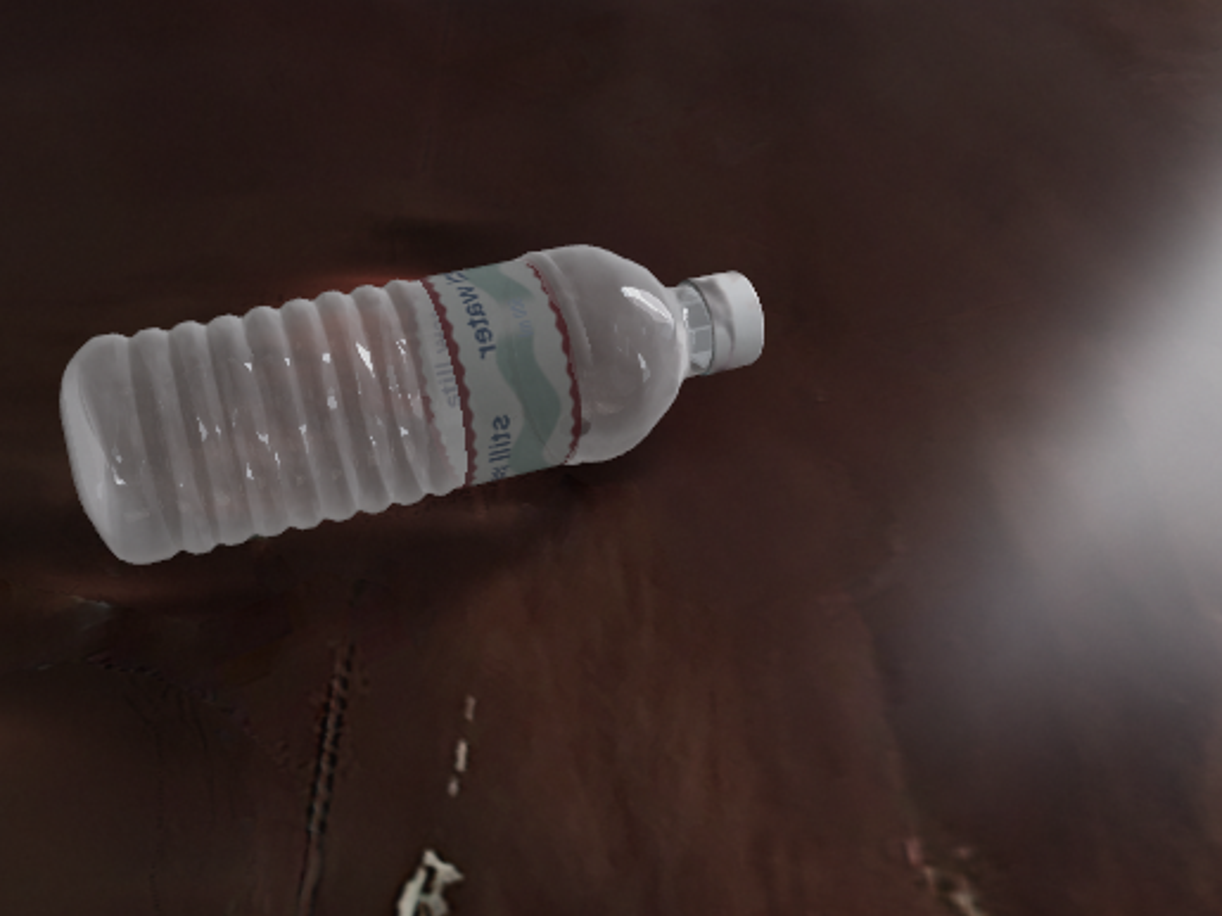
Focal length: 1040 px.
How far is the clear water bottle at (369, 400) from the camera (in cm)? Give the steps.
Real size: about 17.9 cm
Edge pixels: (69, 460), (711, 332)
Size in the image = sqrt((711 - 69)^2 + (460 - 332)^2) = 655 px
Depth = focal length * real size / size in the image = 1040 * 17.9 / 655 = 28.4 cm
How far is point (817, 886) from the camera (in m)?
0.235
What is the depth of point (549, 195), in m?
0.419
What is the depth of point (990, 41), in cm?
50.1
